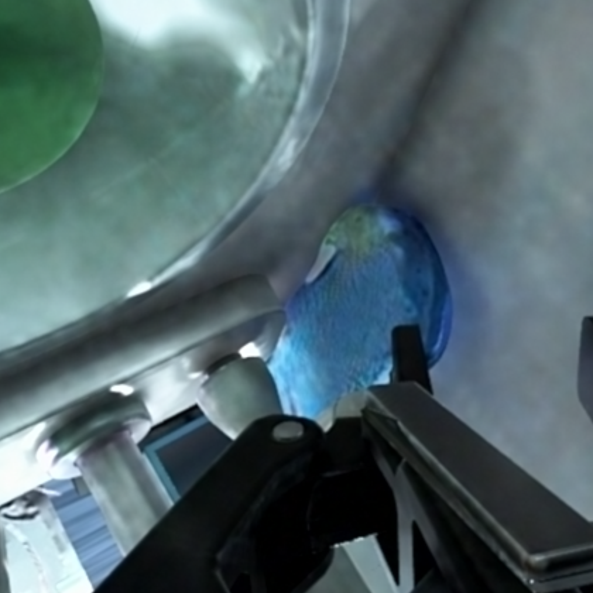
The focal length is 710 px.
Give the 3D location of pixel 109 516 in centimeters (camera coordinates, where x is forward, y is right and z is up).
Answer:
(23.4, -5.9, -7.0)

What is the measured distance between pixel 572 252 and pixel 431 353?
58 millimetres

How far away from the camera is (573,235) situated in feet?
0.64

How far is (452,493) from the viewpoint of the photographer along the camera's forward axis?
83 millimetres

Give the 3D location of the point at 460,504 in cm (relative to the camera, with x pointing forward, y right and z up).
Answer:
(8.1, 1.9, -2.4)

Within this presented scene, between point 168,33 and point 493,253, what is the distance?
116 mm

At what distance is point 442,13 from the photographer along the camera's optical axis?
190 mm

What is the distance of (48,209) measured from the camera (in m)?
0.22

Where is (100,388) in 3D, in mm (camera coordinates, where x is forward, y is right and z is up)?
(228, -59, -29)

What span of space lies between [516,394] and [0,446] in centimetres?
16.5

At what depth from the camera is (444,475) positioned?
0.09 metres

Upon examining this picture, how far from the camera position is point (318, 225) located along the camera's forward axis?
258 mm

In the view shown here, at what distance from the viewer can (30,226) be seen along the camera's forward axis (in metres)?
0.22

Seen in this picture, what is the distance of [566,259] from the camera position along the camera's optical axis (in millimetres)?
199

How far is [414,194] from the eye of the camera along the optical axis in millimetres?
249

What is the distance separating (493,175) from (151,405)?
0.474 feet

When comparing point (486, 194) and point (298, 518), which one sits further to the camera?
point (486, 194)

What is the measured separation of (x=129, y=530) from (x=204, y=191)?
109mm

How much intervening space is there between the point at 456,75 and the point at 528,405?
0.372ft
